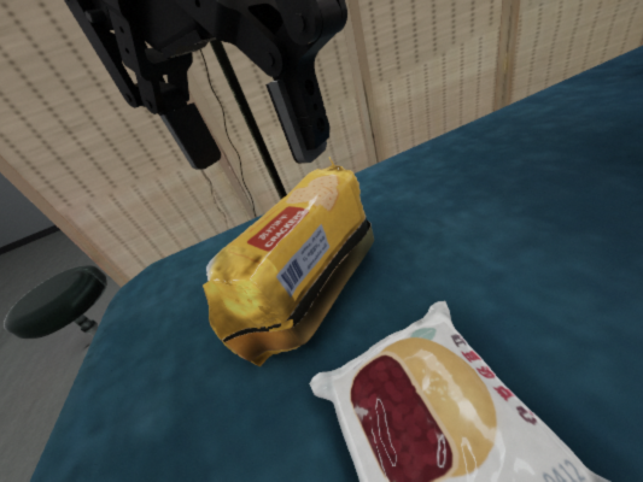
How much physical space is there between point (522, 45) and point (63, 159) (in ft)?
4.734

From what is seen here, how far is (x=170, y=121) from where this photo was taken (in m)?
0.163

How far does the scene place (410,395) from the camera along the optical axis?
115 millimetres

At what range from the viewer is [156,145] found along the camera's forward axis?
76.9cm

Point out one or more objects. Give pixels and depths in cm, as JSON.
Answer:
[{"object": "stool", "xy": [71, 287], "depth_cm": 96.1}, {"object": "yellow snack pack", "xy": [327, 237], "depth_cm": 18.6}]

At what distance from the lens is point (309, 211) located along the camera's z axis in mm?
173

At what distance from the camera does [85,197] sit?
2.502ft

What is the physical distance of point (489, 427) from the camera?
0.324 ft

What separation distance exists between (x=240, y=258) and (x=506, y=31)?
1.192 meters

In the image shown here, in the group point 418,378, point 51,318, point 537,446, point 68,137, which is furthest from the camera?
point 51,318

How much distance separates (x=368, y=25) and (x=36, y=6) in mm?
785

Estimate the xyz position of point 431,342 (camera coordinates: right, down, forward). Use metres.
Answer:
(0.055, 0.050, 0.131)

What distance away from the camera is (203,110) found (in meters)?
0.773

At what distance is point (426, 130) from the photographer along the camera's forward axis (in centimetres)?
100.0

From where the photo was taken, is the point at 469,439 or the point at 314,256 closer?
the point at 469,439

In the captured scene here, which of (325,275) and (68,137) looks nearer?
(325,275)

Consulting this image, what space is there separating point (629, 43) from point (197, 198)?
1591 mm

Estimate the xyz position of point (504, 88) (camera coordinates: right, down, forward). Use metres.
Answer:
(0.675, -0.561, 0.963)
